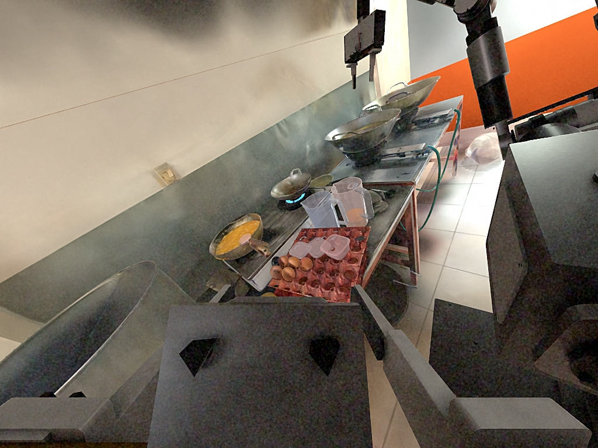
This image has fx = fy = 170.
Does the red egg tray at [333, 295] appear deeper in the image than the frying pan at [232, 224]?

no

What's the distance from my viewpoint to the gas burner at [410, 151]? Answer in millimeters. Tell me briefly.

1101 mm, roughly.

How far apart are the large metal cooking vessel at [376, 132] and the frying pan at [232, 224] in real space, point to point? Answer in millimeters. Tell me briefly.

Roughly 1027 mm.

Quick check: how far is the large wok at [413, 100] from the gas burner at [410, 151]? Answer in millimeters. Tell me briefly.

Best guess: 584 mm.

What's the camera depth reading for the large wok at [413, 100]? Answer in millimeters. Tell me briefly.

It's about 1342 mm away.

